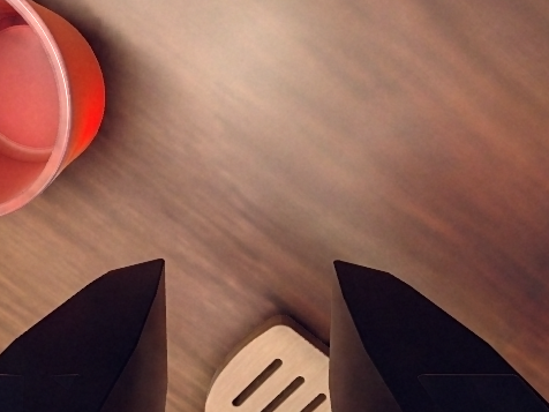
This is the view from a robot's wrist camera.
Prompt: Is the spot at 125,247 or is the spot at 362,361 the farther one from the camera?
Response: the spot at 125,247

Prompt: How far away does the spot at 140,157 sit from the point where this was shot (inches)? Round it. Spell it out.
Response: six inches

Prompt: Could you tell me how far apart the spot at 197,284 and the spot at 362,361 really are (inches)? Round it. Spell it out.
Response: five inches

